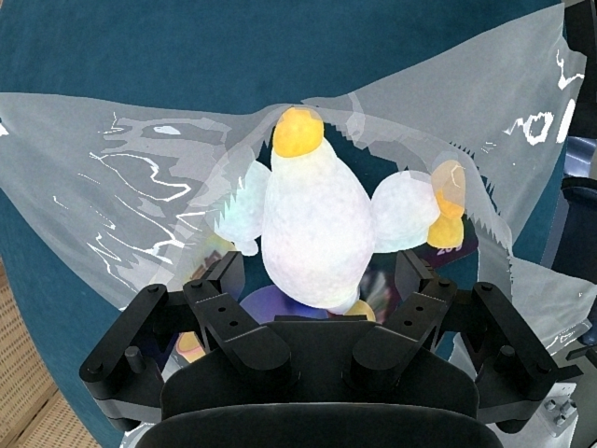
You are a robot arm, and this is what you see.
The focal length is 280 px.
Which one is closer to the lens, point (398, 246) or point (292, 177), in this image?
Point (292, 177) is closer to the camera.
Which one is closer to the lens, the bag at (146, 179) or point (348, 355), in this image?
Point (348, 355) is closer to the camera.
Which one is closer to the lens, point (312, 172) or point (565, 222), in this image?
Point (312, 172) is closer to the camera.
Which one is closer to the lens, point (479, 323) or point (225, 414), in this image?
Point (225, 414) is closer to the camera.
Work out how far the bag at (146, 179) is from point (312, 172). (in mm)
The distance is about 79 millimetres.
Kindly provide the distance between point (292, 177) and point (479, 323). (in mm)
It comes to 106 millimetres.
